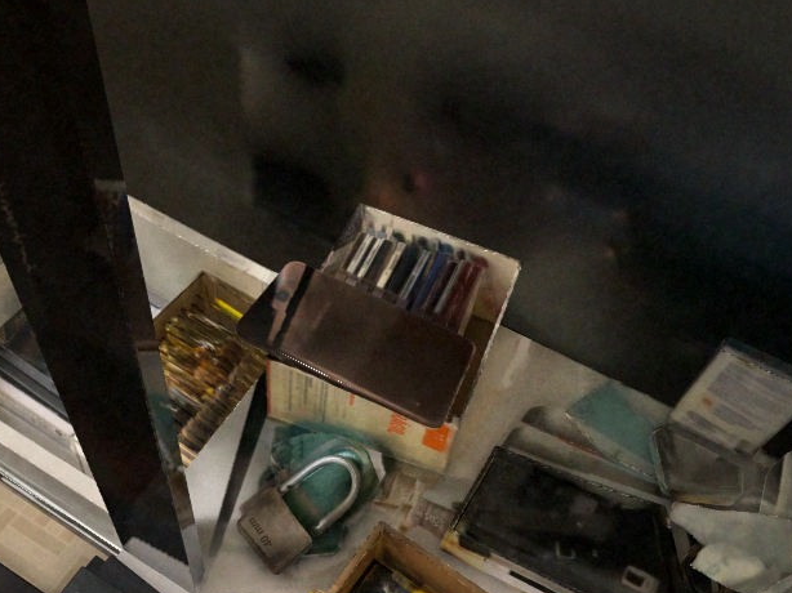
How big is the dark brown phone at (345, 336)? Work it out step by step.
True size ≈ 15.1 cm
Edge pixels: (258, 296), (459, 388)
Apparent size = √((459 − 258)² + (388 − 296)²) = 221 px
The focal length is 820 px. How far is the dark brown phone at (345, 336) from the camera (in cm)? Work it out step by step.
Depth = focal length × true size ÷ apparent size = 820 × 15.1 ÷ 221 = 56.0 cm
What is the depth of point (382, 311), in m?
0.570
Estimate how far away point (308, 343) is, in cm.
55.1
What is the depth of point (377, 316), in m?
0.568
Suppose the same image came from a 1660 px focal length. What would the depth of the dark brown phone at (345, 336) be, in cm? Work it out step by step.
Depth = focal length × true size ÷ apparent size = 1660 × 15.1 ÷ 221 = 113.4 cm
